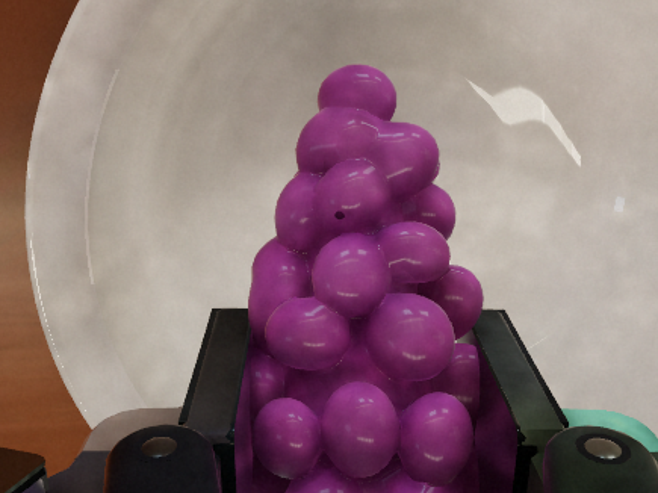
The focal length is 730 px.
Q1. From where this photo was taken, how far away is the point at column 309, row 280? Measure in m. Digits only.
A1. 0.109

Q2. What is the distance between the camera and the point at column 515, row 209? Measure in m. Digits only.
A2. 0.252

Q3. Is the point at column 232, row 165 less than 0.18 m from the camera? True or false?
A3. false

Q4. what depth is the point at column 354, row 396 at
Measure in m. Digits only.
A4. 0.098

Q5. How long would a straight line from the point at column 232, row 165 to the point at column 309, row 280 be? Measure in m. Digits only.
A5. 0.123

